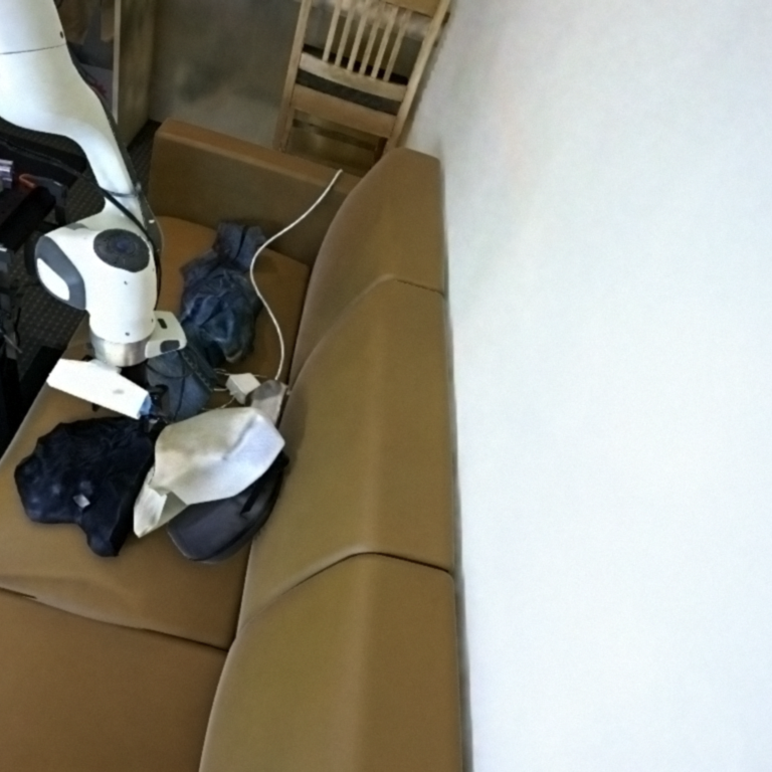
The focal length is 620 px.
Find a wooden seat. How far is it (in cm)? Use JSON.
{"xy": [304, 60], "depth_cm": 224.7}
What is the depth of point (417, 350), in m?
1.068
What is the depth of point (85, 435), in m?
1.162
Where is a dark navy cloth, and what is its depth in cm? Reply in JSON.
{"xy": [102, 446], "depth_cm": 114.8}
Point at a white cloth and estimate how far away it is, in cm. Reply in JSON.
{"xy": [191, 460], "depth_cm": 99.4}
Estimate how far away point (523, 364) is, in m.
0.790
